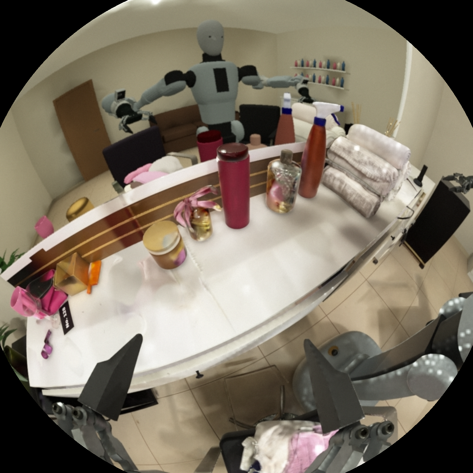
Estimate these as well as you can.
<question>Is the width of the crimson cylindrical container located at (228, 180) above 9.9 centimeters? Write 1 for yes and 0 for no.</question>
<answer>0</answer>
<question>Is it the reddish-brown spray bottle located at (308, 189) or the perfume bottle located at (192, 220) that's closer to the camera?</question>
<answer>perfume bottle</answer>
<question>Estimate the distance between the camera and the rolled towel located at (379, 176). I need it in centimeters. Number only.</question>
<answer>36.2</answer>
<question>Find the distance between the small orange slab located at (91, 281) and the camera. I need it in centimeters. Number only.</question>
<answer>32.8</answer>
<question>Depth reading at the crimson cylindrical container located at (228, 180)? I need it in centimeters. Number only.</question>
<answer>32.1</answer>
